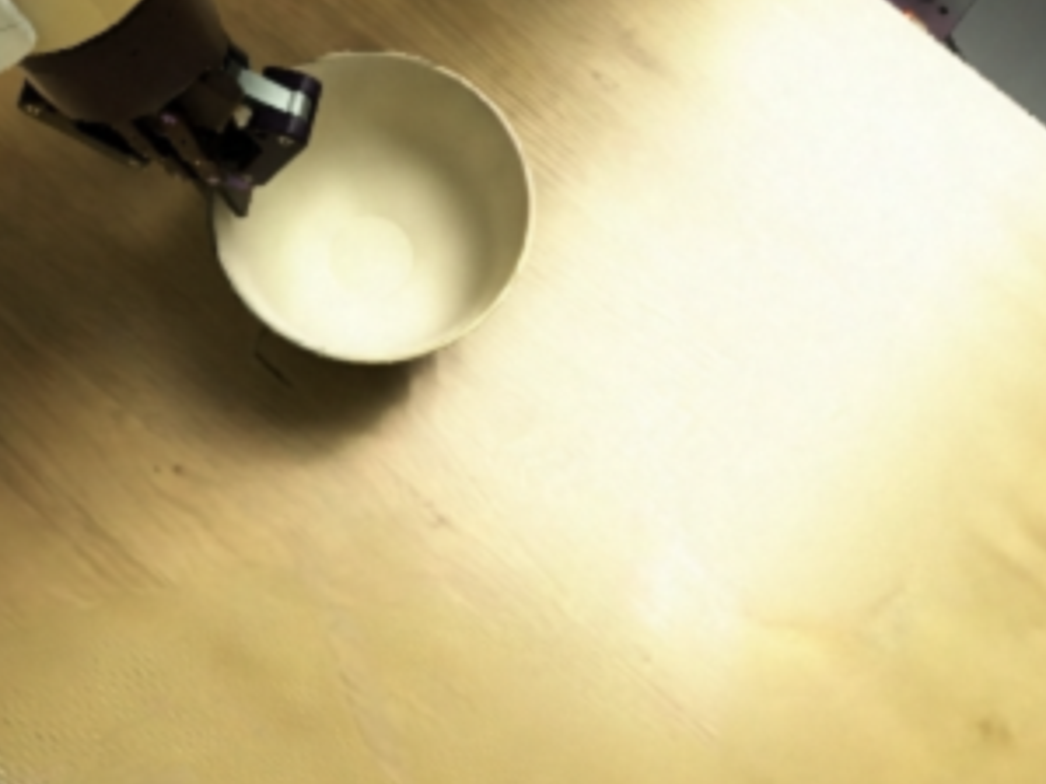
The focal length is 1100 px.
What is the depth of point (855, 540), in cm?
57.8
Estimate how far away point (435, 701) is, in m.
0.552
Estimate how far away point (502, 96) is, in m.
0.597
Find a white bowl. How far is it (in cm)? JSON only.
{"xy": [446, 201], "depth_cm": 56.4}
